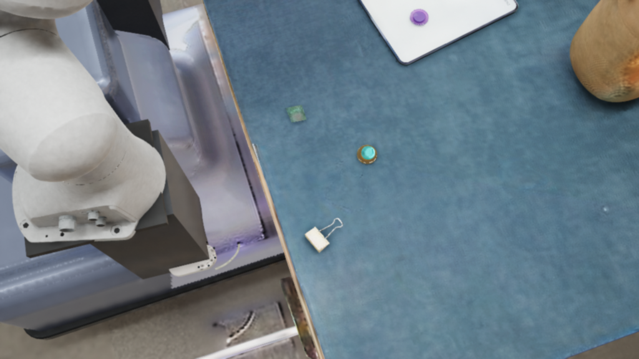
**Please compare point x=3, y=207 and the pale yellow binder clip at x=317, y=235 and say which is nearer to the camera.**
the pale yellow binder clip at x=317, y=235

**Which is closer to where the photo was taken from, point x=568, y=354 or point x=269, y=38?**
point x=568, y=354

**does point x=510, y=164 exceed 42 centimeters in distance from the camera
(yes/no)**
yes

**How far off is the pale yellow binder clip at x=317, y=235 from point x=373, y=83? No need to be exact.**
roughly 27 centimeters

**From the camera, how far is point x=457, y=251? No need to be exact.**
roughly 92 centimeters

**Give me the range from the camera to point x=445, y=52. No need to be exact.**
roughly 102 centimeters

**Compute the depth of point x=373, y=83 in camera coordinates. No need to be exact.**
roughly 101 centimeters

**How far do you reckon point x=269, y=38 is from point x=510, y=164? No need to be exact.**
roughly 43 centimeters

